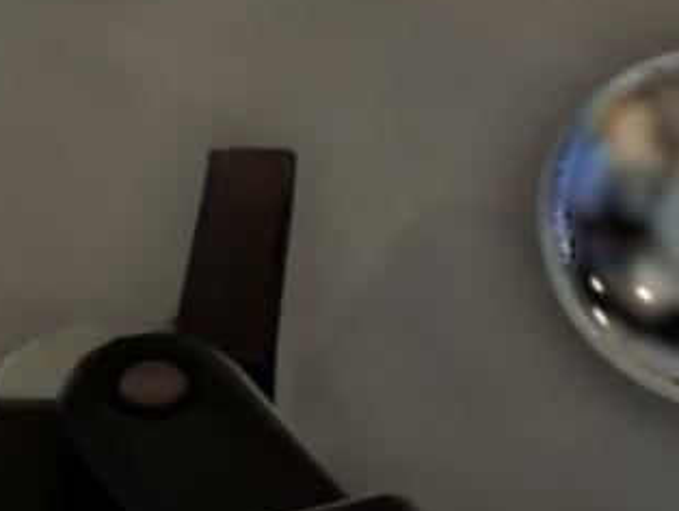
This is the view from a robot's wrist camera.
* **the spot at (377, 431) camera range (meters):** 0.18
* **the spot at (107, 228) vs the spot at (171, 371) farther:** spot at (107, 228)
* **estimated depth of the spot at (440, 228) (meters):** 0.19
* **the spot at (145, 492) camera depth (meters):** 0.11
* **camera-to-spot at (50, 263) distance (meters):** 0.19
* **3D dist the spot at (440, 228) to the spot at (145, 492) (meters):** 0.08
